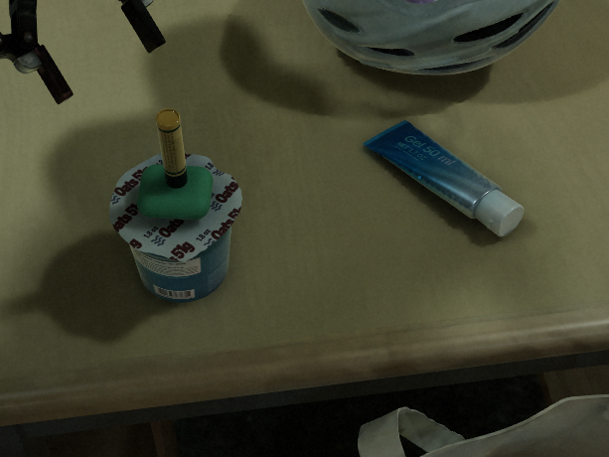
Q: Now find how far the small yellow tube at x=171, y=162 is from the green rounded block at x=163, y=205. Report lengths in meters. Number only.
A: 0.036
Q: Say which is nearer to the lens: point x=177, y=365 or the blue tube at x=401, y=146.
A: point x=177, y=365
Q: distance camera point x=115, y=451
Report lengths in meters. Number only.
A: 1.435
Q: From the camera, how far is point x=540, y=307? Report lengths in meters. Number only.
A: 0.709
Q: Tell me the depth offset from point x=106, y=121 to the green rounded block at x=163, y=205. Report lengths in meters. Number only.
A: -0.190
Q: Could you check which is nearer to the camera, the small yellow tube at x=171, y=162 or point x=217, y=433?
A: small yellow tube at x=171, y=162
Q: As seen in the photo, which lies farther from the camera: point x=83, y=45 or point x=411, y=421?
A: point x=83, y=45
